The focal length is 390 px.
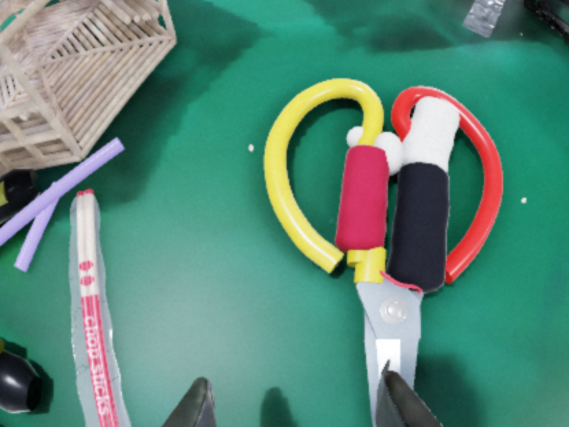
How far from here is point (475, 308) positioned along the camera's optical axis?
15.6 cm

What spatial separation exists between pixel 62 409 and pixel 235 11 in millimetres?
251

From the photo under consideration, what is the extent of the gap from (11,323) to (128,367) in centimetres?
6.8

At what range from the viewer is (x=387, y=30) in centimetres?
22.5

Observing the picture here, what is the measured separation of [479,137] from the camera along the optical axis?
0.175 meters

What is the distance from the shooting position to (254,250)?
0.169 metres

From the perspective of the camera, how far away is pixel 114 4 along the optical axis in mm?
202

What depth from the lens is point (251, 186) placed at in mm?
182

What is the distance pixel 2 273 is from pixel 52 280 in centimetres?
3.5

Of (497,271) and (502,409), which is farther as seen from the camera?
(497,271)

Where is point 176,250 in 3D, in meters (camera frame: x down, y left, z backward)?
(0.017, 0.048, -0.169)

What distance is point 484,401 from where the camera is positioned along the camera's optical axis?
5.47 inches

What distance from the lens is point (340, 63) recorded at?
0.213 meters

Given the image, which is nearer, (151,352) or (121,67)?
(151,352)

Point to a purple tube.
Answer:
(3, 232)

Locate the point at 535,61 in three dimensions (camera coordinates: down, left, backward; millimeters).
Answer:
(-103, -177, -218)

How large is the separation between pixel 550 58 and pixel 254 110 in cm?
21.8

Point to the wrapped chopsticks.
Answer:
(99, 361)

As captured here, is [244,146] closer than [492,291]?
No
